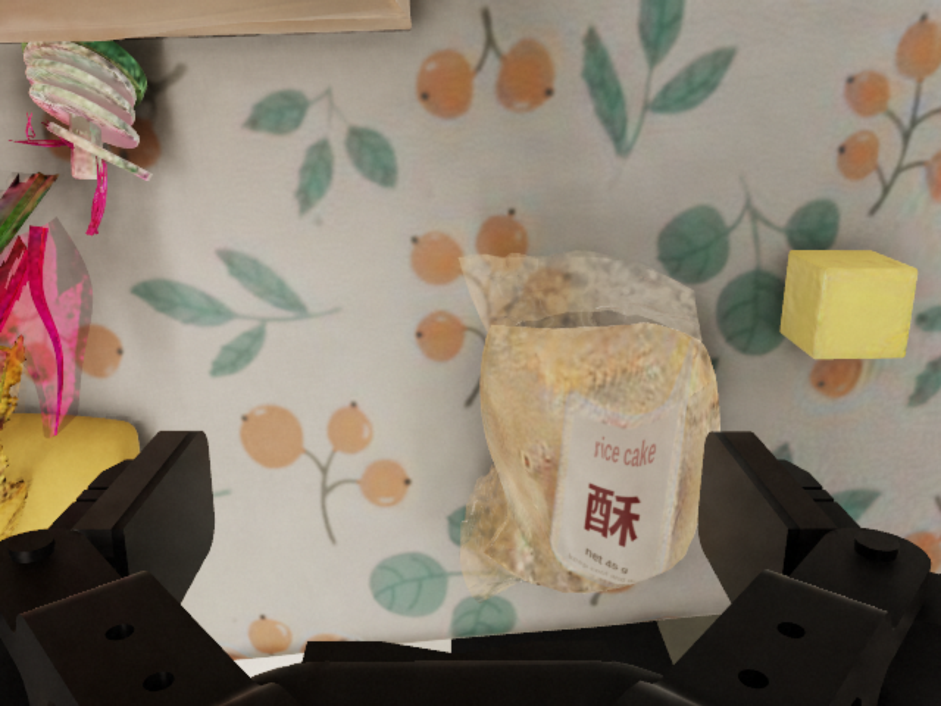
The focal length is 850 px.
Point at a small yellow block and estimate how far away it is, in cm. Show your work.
Position in the image: (863, 299)
Edges: (784, 304), (913, 304)
Apparent size = 913 − 784 = 129 px
Physical size ≈ 4.6 cm
Depth = focal length × physical size ÷ apparent size = 850 × 4.6 ÷ 129 = 30.3 cm
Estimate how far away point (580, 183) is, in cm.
32.2
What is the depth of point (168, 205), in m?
0.32
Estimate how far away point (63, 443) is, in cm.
32.3
